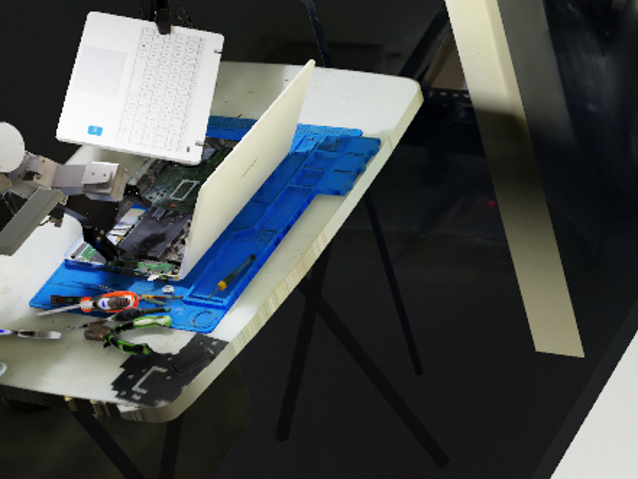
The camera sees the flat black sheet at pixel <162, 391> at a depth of 345cm.
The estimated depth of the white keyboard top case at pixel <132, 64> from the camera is 380cm.
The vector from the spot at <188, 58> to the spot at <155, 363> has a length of 53cm.
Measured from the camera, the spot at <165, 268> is 365cm away.
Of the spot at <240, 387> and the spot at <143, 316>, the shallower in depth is the spot at <143, 316>.
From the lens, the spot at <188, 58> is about 383cm away.
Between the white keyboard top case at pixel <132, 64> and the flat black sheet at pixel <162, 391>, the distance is 57cm.
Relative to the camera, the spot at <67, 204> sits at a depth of 358cm.
